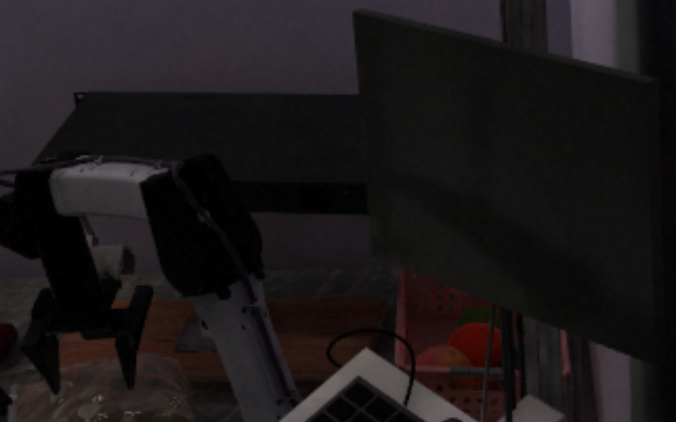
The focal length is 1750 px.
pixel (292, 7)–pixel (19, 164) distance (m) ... 0.48
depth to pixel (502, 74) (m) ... 1.25
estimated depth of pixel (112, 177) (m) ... 1.85
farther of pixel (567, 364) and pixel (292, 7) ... pixel (292, 7)
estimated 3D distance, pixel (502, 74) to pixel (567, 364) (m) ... 0.92
